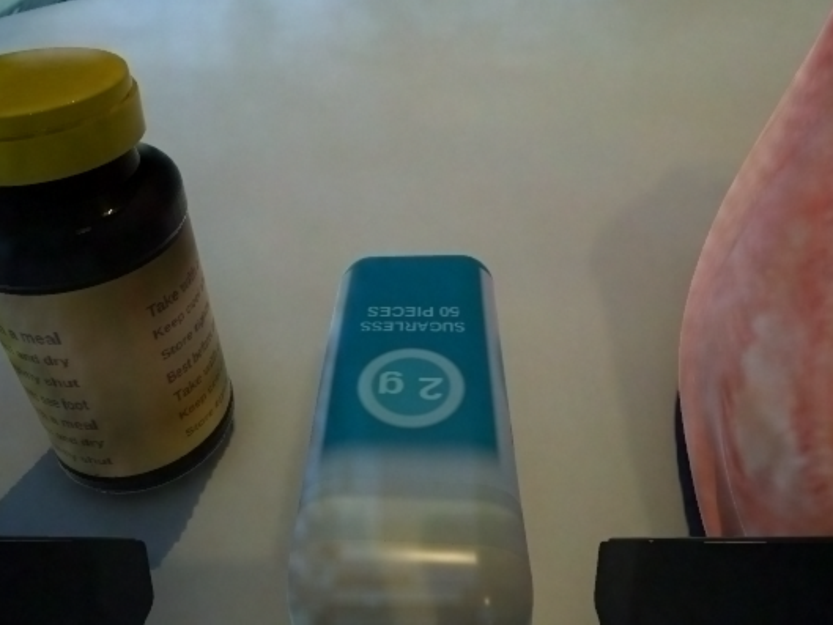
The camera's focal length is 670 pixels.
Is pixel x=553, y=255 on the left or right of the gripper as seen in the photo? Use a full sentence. To reach pixel x=553, y=255, the hand has to go right.
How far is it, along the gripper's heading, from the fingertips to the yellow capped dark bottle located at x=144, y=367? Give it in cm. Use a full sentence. The axial distance from the jaws to the yellow capped dark bottle located at x=144, y=367 is 6.1 cm.
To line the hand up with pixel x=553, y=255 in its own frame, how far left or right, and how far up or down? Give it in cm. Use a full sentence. To center pixel x=553, y=255 on the tool axis, the gripper moves 6.1 cm right and 1.1 cm down.
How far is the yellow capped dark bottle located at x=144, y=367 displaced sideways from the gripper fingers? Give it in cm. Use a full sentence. To be in line with the yellow capped dark bottle located at x=144, y=367, the fingertips should slide 5.8 cm left.
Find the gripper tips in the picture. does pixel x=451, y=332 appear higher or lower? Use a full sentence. Pixel x=451, y=332 is higher in the picture.
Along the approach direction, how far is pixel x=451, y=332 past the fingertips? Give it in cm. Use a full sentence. Depth-wise, along the approach, pixel x=451, y=332 lies in front of the fingers by 5.1 cm.
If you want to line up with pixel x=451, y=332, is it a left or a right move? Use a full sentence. Relative to my fingers, pixel x=451, y=332 is on my right.
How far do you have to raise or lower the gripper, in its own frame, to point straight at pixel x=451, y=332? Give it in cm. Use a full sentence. The gripper's vertical error to pixel x=451, y=332, expressed in its own frame, is 1.4 cm up.
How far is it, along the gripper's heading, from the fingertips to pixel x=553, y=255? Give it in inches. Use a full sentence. The along-axis distance from the fingertips to pixel x=553, y=255 works out to 6.8 in.
